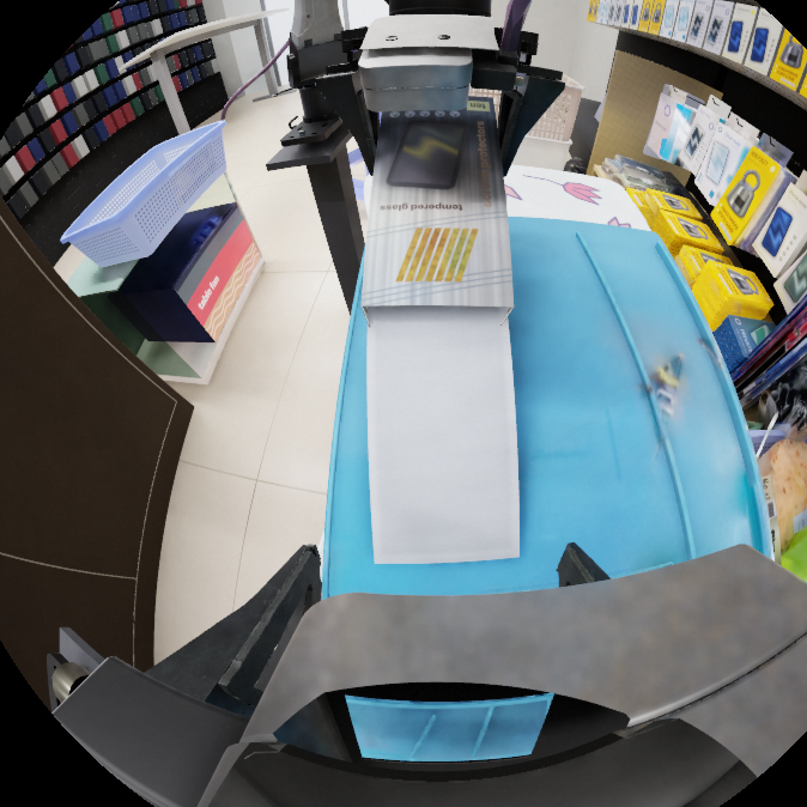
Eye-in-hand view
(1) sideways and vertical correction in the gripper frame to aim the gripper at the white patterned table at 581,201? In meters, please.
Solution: 0.163 m right / 0.130 m up
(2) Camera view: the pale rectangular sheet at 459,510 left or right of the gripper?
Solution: right
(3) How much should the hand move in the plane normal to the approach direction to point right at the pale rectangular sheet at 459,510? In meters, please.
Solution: 0.010 m right / 0.029 m down
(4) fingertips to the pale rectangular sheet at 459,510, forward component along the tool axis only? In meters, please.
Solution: approx. 0.050 m
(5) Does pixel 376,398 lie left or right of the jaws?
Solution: left
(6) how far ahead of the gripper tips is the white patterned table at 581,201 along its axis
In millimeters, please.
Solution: approx. 327 mm
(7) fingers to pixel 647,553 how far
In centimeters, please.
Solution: approx. 13.9 cm
